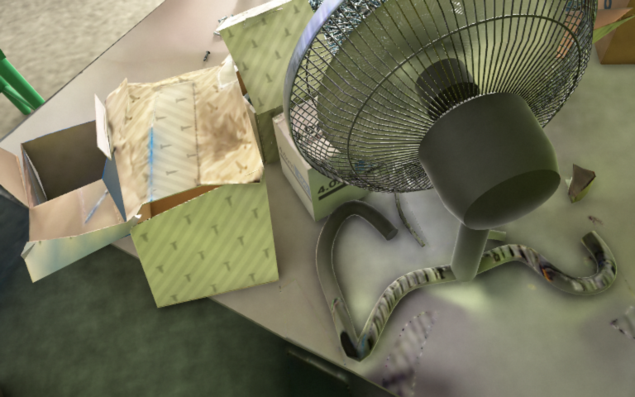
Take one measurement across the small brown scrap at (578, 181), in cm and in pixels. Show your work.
Actual size ~ 4.2 cm
Endpoints: (570, 200), (585, 168)
Size in pixels = sqrt((585 - 570)**2 + (200 - 168)**2) = 35 px
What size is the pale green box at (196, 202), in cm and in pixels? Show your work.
Actual size ~ 26.5 cm
Endpoints: (168, 78), (218, 294)
Size in pixels = sqrt((218 - 168)**2 + (294 - 78)**2) = 222 px
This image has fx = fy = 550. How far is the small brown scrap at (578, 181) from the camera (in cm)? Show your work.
Distance from the camera = focal length * actual size / size in pixels = 550 * 4.2 / 35 = 66.0 cm
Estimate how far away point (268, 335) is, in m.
0.61
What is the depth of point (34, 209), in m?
0.60
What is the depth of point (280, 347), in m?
0.60
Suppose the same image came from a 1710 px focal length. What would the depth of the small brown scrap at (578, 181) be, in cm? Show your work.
Distance from the camera = focal length * actual size / size in pixels = 1710 * 4.2 / 35 = 205.2 cm
